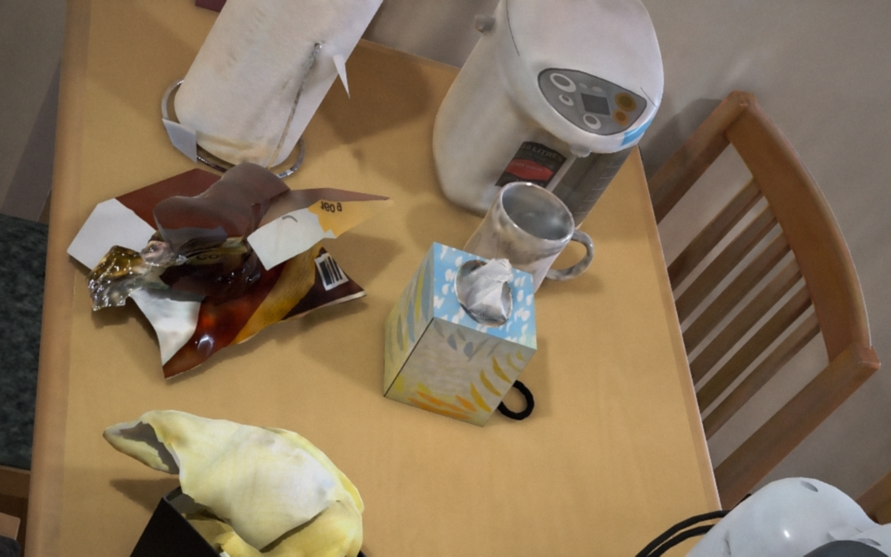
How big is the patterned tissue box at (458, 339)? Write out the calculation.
Real size ≈ 17.0 cm
Edges: (436, 414), (483, 258)
Size in pixels = sqrt((483 - 436)^2 + (414 - 258)^2) = 163 px
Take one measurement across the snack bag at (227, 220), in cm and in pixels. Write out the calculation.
Real size ≈ 10.6 cm
Edges: (211, 186), (255, 280)
Size in pixels = sqrt((255 - 211)^2 + (280 - 186)^2) = 104 px
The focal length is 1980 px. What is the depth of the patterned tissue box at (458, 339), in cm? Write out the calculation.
Depth = focal length * real size / size in pixels = 1980 * 17.0 / 163 = 206.5 cm
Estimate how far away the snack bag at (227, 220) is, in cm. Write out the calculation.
Depth = focal length * real size / size in pixels = 1980 * 10.6 / 104 = 201.8 cm
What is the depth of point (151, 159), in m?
2.15
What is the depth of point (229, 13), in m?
2.12
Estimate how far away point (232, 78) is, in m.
2.13
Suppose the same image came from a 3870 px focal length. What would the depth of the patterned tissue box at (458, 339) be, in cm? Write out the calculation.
Depth = focal length * real size / size in pixels = 3870 * 17.0 / 163 = 403.6 cm
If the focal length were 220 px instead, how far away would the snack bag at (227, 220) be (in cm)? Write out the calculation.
Depth = focal length * real size / size in pixels = 220 * 10.6 / 104 = 22.4 cm
